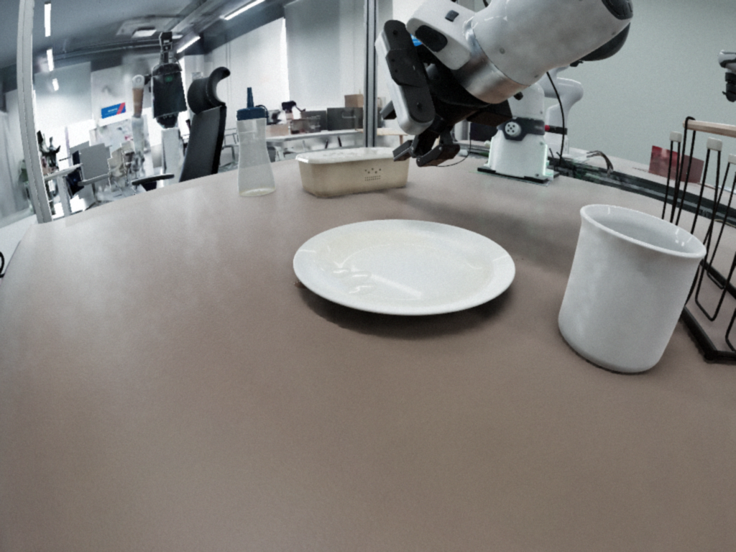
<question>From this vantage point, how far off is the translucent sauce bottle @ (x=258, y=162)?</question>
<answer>About 562 mm</answer>
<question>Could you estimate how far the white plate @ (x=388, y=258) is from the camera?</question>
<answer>About 312 mm</answer>
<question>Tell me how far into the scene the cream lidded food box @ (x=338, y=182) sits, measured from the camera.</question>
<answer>About 542 mm</answer>
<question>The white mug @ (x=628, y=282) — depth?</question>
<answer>About 152 mm</answer>
